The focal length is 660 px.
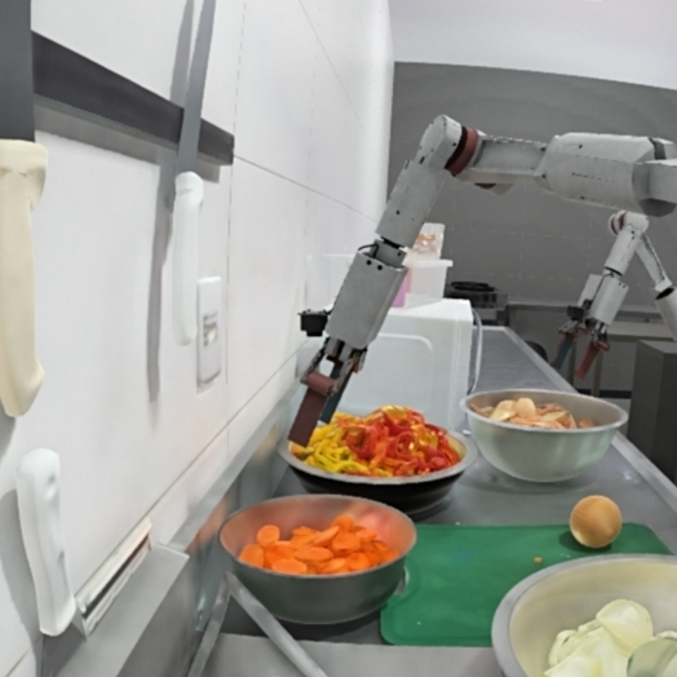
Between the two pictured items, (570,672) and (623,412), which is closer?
(570,672)

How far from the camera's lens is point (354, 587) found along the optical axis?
2.128 ft

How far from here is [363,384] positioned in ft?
4.453

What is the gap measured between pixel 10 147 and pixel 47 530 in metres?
0.210

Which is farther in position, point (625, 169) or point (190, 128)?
point (190, 128)

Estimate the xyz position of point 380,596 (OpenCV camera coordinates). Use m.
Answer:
(0.041, 0.278, 0.676)

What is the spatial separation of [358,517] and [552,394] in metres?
0.637

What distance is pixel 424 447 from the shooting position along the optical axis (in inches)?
39.91

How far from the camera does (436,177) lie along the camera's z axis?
0.593 meters

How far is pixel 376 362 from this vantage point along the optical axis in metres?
1.346

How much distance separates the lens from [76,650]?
41.3 centimetres

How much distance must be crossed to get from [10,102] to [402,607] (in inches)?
25.31

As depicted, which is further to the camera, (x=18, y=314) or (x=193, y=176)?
(x=193, y=176)

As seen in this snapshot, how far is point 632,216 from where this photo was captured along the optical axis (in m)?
1.122

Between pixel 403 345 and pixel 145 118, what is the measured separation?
2.964 ft

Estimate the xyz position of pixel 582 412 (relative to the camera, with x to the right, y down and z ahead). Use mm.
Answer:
(488, 149, 1258)

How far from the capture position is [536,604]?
0.566 metres
